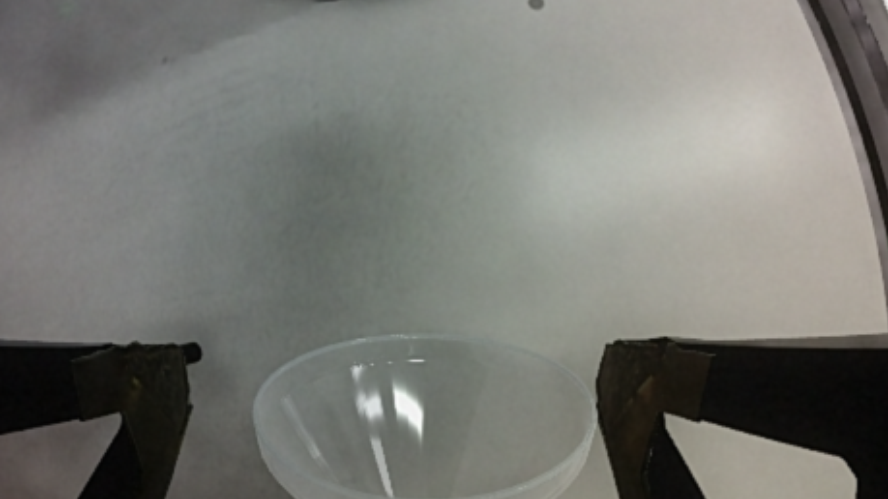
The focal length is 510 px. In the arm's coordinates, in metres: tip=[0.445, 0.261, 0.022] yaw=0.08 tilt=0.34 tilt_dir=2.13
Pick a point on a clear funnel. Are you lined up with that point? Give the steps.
Clear funnel: pixel (374, 438)
Spot straight below the gripper: (414, 363)
Gap right in the image ≈ -0.007 m
Gap up in the image ≈ -0.016 m
Image right, in the arm's axes = (cos(yaw), sin(yaw)) = (cos(0.08), sin(0.08)) = (0.997, 0.080)
Image up, in the arm's axes = (-sin(yaw), cos(yaw)) = (-0.080, 0.997)
Move = gap right × image right + gap up × image up = -0.007 × (0.997, 0.080) + (-0.016) × (-0.080, 0.997) = (-0.006, -0.017) m
Goal = tip + move = (0.445, 0.261) + (-0.006, -0.017) = (0.439, 0.244) m
Length of the move = √((-0.006)² + (-0.017)²) = 0.018 m
Lined up (within 0.02 m)? 0.018 < 0.02, so yes
